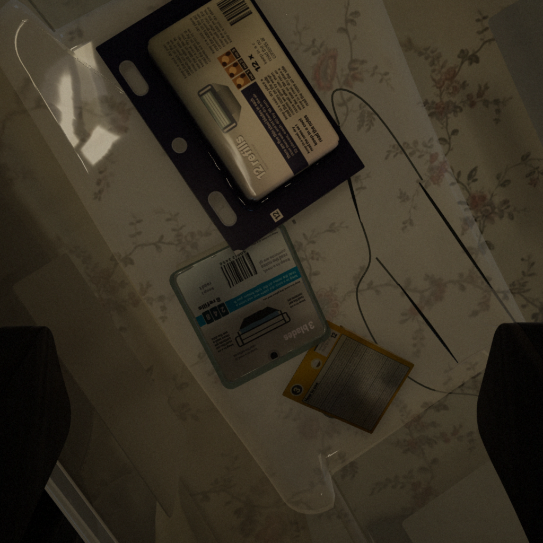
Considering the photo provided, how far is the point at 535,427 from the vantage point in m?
0.07

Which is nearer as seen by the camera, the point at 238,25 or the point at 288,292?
the point at 238,25

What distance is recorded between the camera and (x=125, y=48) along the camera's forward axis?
0.43 meters

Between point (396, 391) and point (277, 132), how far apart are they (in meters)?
0.27

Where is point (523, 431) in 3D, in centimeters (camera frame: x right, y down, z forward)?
(3.5, 2.2, 7.6)

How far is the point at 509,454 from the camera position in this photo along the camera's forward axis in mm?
81

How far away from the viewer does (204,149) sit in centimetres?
43.3

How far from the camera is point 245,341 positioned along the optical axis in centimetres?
46.0

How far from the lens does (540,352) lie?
7.6 cm

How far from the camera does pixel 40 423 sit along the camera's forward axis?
8.1 centimetres

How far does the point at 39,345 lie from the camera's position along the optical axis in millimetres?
81

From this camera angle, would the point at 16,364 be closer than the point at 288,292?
Yes

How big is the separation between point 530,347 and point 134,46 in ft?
1.39

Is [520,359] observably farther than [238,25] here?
No

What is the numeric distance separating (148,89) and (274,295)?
19.0 centimetres

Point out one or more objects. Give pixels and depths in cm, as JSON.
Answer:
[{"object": "yellow packet", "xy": [361, 395], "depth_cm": 51.5}]

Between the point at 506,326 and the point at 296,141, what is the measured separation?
356 millimetres

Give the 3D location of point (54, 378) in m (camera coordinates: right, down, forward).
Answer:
(-0.034, 0.017, 0.087)
